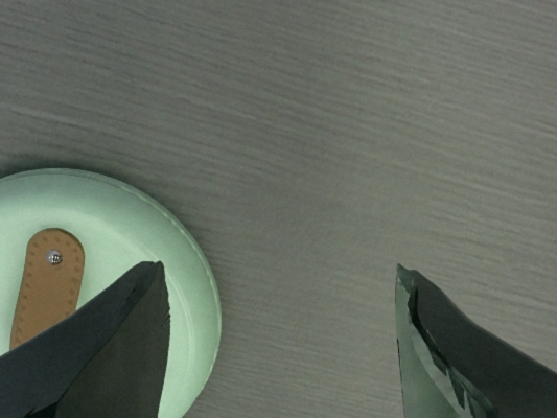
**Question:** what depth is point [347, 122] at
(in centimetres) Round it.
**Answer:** 27cm

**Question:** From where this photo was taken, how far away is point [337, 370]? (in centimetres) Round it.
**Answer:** 30cm

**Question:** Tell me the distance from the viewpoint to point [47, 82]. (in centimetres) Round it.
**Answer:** 27cm

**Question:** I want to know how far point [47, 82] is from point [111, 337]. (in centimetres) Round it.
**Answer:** 19cm

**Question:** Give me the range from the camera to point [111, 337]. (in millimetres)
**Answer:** 103mm

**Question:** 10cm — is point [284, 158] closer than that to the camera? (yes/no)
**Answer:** no

